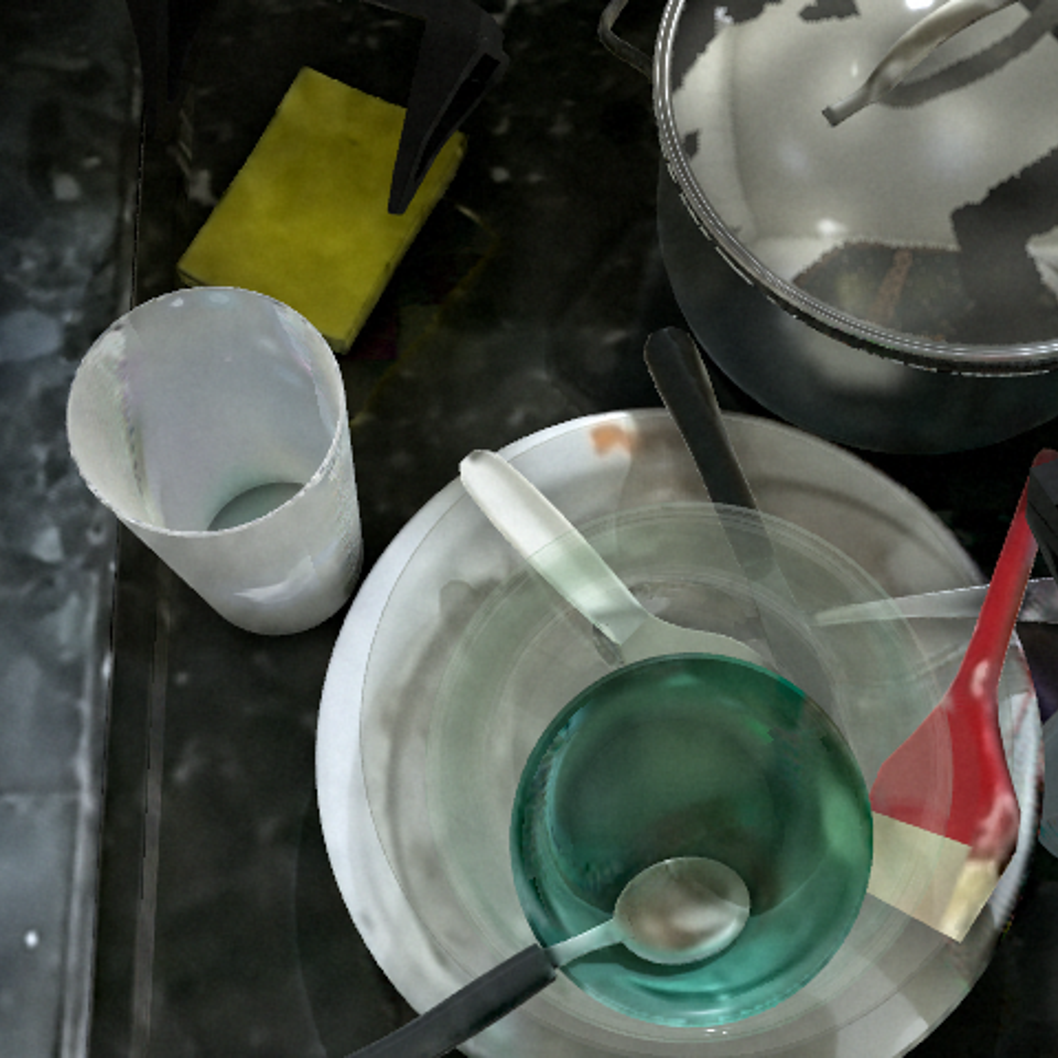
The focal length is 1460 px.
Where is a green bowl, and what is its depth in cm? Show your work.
Position in the image: (728, 774)
Edge pixels: (509, 839), (872, 839)
Apparent size = 872 - 509 = 363 px
Physical size: about 12.0 cm
Distance = focal length * physical size / apparent size = 1460 * 12.0 / 363 = 48.3 cm
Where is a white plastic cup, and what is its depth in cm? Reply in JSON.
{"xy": [201, 474], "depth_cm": 57.4}
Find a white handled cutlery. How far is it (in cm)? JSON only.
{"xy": [514, 512], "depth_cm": 53.6}
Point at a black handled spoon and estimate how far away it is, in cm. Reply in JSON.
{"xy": [704, 915], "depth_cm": 50.7}
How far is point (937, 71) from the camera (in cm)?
52.0
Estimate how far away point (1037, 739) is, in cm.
53.6
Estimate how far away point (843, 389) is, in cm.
56.3
